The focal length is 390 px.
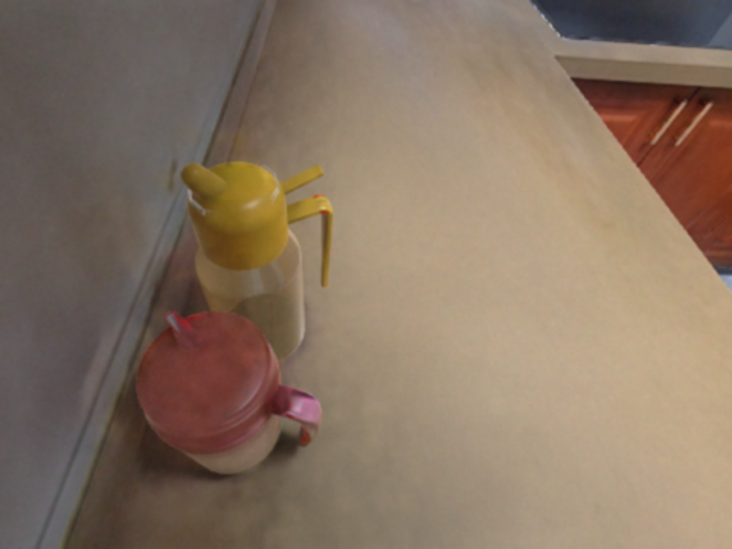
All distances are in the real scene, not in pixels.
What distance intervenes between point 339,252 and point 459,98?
1.373 feet

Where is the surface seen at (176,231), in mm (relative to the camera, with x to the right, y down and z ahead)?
(-182, -41, 363)

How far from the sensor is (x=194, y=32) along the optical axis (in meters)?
0.40

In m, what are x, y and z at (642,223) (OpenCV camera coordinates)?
(0.355, -0.066, 0.517)

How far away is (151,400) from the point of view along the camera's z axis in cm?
20.3

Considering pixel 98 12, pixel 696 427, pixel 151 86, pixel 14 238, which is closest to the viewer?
pixel 14 238

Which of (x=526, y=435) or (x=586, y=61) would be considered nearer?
(x=526, y=435)

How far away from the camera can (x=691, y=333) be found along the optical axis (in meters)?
0.41

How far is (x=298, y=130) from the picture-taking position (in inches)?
22.73

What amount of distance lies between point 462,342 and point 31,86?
0.36 metres

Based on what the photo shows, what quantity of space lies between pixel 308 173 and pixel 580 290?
340 millimetres

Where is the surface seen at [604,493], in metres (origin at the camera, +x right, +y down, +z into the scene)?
(0.184, 0.169, 0.310)

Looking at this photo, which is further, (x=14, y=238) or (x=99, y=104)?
(x=99, y=104)

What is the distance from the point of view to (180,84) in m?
0.36

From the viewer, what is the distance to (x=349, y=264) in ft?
1.40

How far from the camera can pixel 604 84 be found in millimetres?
910

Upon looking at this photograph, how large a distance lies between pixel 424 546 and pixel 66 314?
0.905ft

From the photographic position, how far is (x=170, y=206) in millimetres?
348

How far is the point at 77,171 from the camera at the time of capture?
0.22m

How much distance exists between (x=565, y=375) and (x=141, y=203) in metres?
0.40

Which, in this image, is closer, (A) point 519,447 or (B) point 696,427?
(A) point 519,447

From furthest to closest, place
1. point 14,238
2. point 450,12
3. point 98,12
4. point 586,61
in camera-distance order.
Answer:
point 450,12 → point 586,61 → point 98,12 → point 14,238

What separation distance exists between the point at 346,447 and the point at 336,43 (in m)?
0.76
